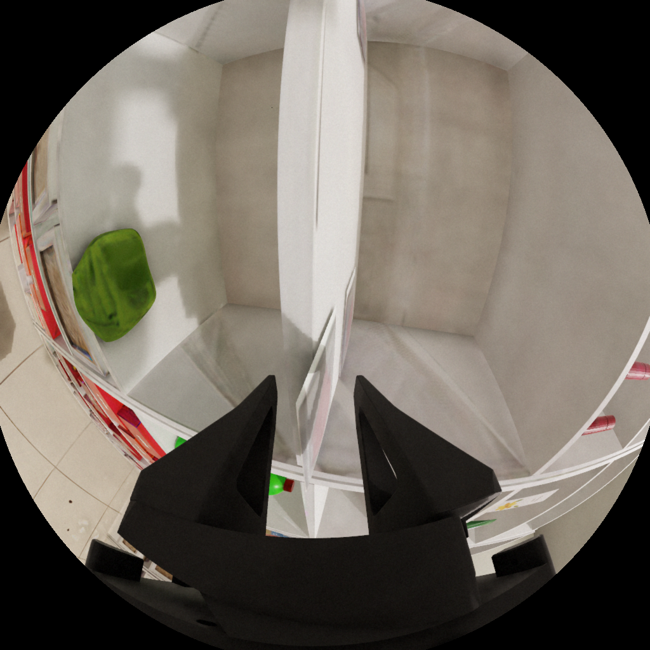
1. My fingers vs the point at (89, 233): how far apart, left to right (m)?
left by 0.238 metres
2. Determine if the end effector, advanced 0.05 metres along its pointing direction, would still be short of the window gift box at pixel (61, 306).
yes
3. please estimate depth for the green cloth at pixel (115, 301)
(in m)
roughly 0.170 metres
4. Estimate how much forward motion is left before the fingertips draw even with the point at (125, 336). (in m)
roughly 0.109 metres
5. How far into the scene is the point at (159, 301), counting from the camera (m)?
roughly 0.271 metres
6. For alignment with the window gift box at pixel (61, 306), what lateral step should the arm take (m)?
left by 0.418 metres
